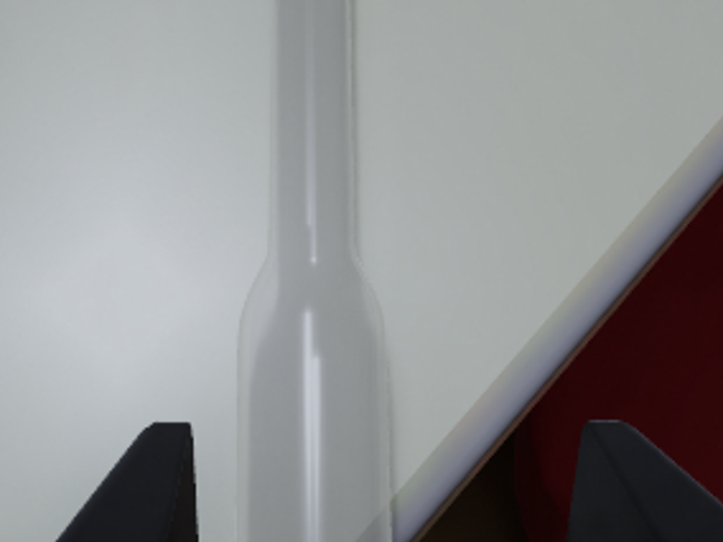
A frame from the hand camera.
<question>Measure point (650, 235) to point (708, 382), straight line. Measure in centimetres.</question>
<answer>The vector from point (650, 235) to point (708, 382) has a length of 28.3 cm.</answer>
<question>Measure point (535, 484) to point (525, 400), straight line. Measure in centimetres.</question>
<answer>The vector from point (535, 484) to point (525, 400) has a length of 29.4 cm.</answer>
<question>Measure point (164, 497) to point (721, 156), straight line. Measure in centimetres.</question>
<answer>The vector from point (164, 497) to point (721, 156) has a length of 8.7 cm.</answer>
